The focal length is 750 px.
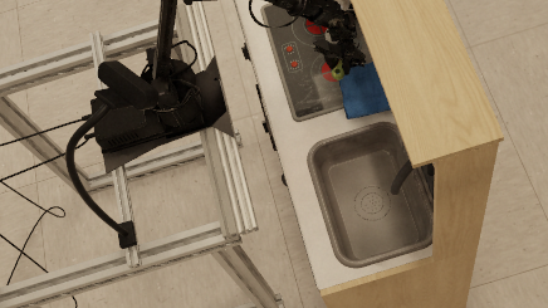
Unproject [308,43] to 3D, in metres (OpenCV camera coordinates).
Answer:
(0.067, -0.213, 1.450)

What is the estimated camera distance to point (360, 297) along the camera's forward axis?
4.301 feet

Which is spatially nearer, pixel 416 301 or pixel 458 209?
pixel 458 209

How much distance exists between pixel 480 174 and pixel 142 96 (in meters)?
0.441

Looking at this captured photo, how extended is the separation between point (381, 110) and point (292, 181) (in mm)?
208

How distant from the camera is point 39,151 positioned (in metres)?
1.775

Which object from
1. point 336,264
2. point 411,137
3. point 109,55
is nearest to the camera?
point 411,137

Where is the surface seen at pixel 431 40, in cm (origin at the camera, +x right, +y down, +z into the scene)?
(19.5, -14.0, 92.4)

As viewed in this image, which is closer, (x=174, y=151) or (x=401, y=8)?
(x=401, y=8)

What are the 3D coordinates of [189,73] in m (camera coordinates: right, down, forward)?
(-0.146, -0.138, 1.298)

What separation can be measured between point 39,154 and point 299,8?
87.2 centimetres

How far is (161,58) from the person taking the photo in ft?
3.973

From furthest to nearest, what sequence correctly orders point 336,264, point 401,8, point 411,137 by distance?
1. point 336,264
2. point 401,8
3. point 411,137

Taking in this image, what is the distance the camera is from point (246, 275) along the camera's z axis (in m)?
1.472

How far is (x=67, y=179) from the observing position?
1903mm

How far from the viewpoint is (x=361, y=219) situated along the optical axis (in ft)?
4.408

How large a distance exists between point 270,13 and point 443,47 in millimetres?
634

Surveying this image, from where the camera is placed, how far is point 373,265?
49.20 inches

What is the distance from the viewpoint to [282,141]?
1377mm

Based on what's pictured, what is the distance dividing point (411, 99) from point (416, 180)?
1.374 feet

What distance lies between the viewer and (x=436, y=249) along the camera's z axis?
46.26 inches

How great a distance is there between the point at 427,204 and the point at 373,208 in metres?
0.114
